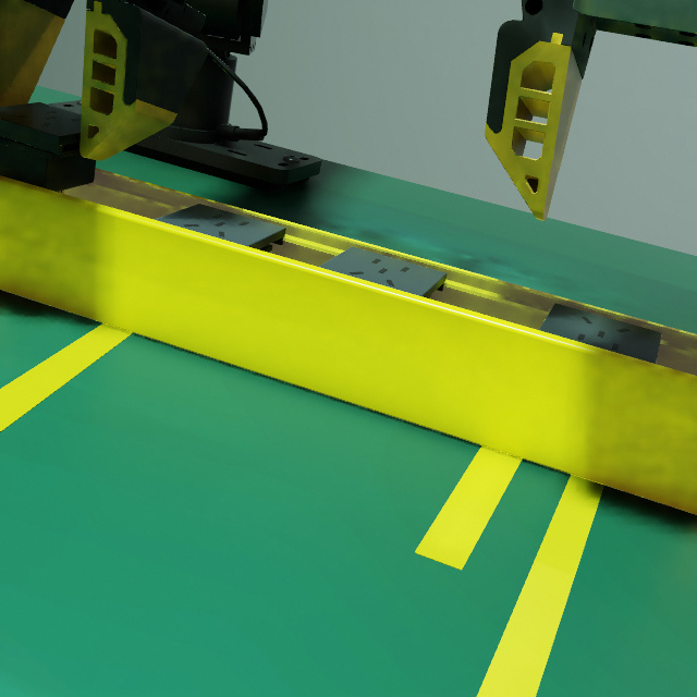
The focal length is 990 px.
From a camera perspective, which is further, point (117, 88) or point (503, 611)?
point (117, 88)

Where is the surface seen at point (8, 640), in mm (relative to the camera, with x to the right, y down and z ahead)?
(-80, 69, 234)

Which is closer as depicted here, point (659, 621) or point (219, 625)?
point (219, 625)

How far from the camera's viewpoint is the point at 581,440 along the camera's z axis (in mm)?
359

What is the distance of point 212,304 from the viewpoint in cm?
39.5

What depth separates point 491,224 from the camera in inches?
27.79

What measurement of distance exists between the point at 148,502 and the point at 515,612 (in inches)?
4.44

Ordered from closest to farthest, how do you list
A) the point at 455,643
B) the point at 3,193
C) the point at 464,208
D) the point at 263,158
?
1. the point at 455,643
2. the point at 3,193
3. the point at 263,158
4. the point at 464,208

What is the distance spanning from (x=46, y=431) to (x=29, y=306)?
0.362 ft

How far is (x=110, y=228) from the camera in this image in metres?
0.40

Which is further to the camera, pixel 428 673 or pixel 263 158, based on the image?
pixel 263 158

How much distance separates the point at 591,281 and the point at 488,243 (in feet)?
0.25

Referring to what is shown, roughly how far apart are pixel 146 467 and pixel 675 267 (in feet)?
1.58

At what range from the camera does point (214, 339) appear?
0.40 m

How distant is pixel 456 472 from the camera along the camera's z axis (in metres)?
0.35

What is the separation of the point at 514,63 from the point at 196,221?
148 millimetres

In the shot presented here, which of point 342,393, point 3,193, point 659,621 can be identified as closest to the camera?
point 659,621

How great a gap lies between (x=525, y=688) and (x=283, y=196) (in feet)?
1.55

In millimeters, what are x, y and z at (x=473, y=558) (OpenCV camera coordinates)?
(38, 64, 303)

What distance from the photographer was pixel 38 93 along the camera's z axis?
0.85 m

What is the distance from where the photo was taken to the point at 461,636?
0.27m

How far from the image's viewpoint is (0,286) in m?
0.43

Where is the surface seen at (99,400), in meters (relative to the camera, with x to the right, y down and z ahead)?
(-0.089, 0.019, 0.354)
